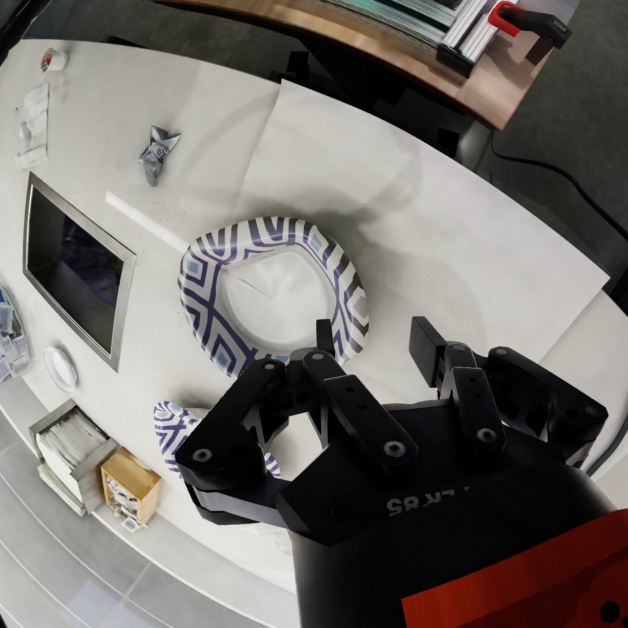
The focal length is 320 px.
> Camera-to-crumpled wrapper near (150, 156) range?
It's 24.5 cm away.
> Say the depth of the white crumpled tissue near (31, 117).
About 28.5 cm from the camera.
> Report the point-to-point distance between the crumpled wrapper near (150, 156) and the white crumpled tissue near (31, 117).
31.1 cm
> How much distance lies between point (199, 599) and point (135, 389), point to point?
It's about 46.3 cm.
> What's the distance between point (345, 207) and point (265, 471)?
Approximately 19.0 cm.
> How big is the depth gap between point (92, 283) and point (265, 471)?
By about 59.4 cm.
